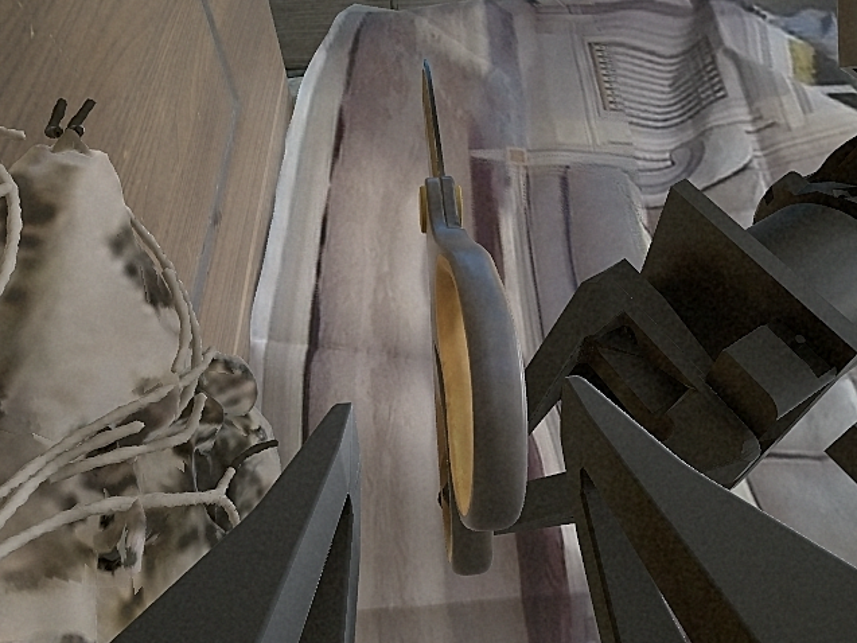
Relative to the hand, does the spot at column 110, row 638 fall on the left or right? left
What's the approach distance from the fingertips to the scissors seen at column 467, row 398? 3.2 centimeters
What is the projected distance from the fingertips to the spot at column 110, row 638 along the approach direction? 1.1 centimeters
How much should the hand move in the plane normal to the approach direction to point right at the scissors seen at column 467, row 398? right by 0.4 centimeters, down by 2.6 centimeters
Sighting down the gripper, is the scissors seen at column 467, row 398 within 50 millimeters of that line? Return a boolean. true
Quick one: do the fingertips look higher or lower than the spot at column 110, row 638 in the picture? higher
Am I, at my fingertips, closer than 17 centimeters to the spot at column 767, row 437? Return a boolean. true
